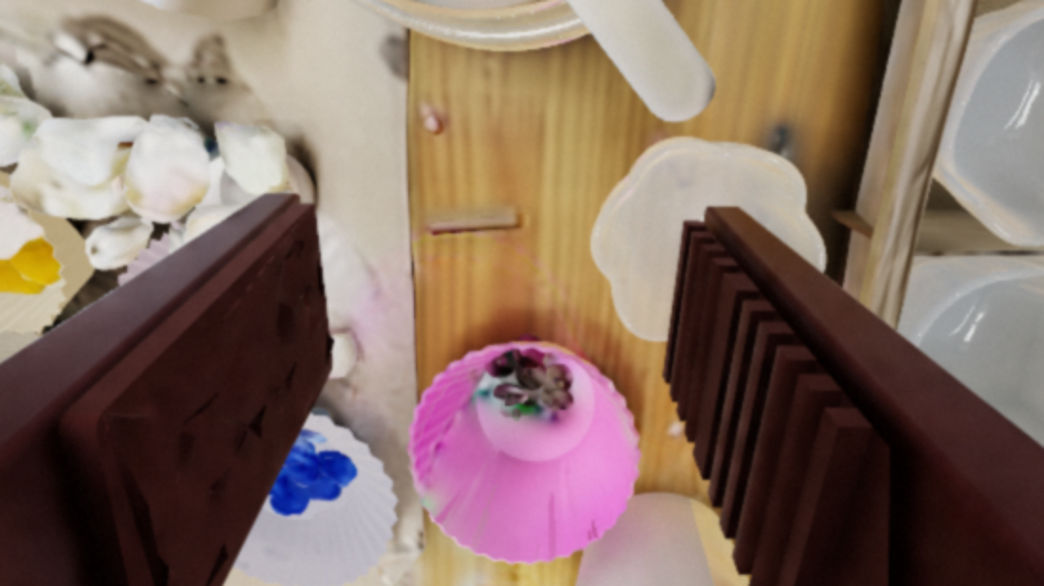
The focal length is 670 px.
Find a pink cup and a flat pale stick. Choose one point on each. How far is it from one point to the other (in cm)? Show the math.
Pink cup: pixel (530, 490), depth: about 24.0 cm
Flat pale stick: pixel (650, 33), depth: about 10.2 cm
Difference in the image plane: about 10.6 cm
Depth difference = 24.0 - 10.2 = 13.8 cm
Distance = sqrt(difference in the image plane^2 + depth difference^2) = sqrt(10.6^2 + 13.8^2) = 17.4 cm
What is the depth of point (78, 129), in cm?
18.6
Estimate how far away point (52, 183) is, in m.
0.19
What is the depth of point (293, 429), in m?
0.07
